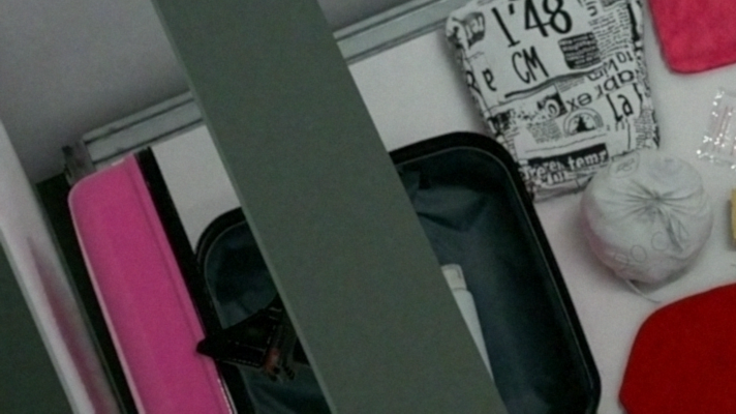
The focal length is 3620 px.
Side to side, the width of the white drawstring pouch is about 16 cm.
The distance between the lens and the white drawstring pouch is 435 cm.
